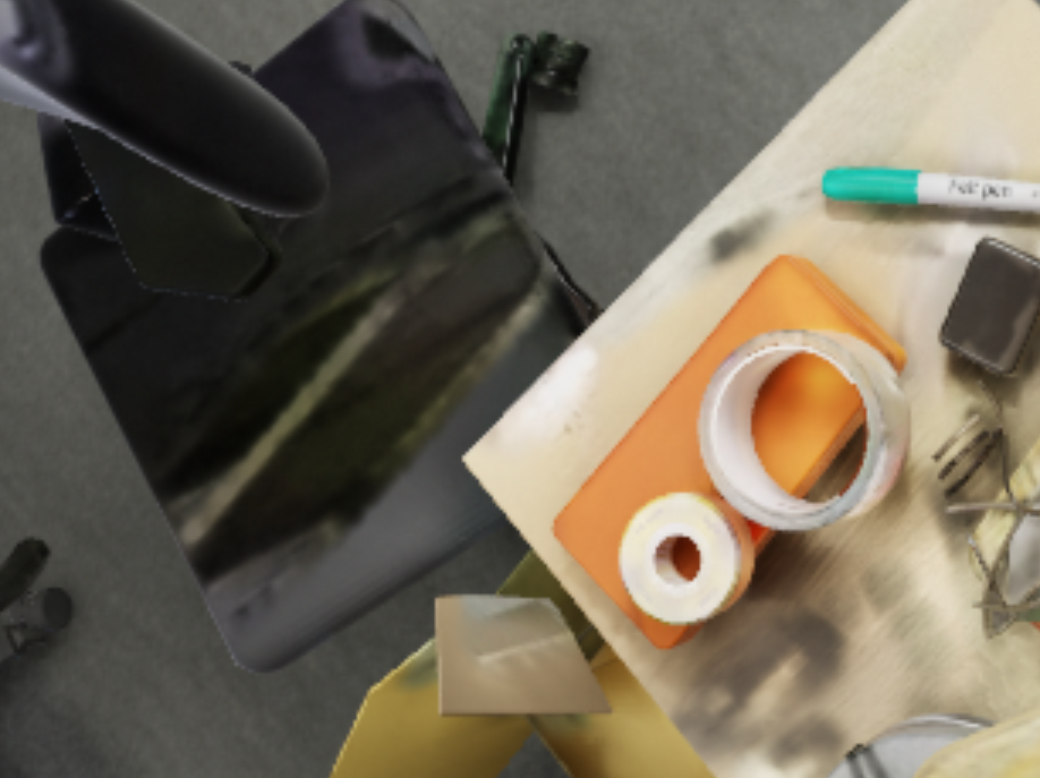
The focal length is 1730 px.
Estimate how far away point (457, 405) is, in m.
1.485
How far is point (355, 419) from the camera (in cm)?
152.1
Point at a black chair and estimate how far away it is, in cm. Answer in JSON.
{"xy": [321, 314], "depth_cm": 153.1}
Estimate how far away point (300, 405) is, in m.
1.540
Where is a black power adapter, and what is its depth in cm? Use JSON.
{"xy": [983, 304], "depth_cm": 83.9}
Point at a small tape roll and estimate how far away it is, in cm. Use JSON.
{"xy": [644, 538], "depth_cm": 86.9}
